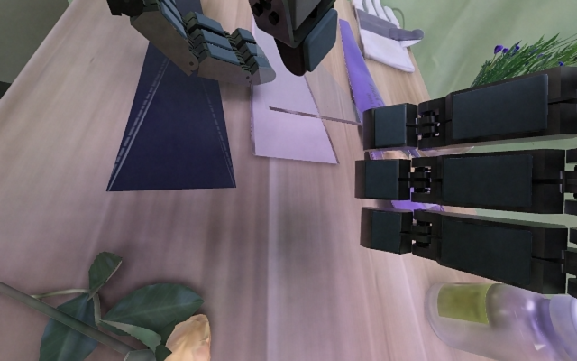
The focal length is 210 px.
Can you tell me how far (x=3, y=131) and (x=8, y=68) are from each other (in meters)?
1.260

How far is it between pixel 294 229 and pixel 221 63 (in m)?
0.188

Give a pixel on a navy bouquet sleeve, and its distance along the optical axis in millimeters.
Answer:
(161, 146), 213 millimeters

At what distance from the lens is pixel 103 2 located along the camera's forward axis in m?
0.264

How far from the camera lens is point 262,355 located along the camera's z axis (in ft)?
0.569

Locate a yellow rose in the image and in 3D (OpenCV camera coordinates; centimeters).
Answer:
(73, 340), at (-14.4, 10.7, 14.0)

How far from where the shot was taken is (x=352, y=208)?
26.5 cm

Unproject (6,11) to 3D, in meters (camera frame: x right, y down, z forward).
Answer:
(-1.326, -0.795, 0.980)

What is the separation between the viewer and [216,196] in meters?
0.213

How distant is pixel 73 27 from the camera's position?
9.30 inches

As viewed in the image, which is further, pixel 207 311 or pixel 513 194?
pixel 207 311

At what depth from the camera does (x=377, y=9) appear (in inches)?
20.44

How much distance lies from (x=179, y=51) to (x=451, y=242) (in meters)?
0.246

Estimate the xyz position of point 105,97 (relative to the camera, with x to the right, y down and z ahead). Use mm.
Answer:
(-191, -87, 216)

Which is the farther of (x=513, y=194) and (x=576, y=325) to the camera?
(x=576, y=325)

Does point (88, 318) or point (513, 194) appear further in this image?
point (88, 318)

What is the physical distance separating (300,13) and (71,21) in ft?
1.062

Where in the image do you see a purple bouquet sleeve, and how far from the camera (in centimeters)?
(362, 96), 34.6 centimeters

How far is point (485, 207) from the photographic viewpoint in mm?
96

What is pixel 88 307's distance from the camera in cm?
15.0
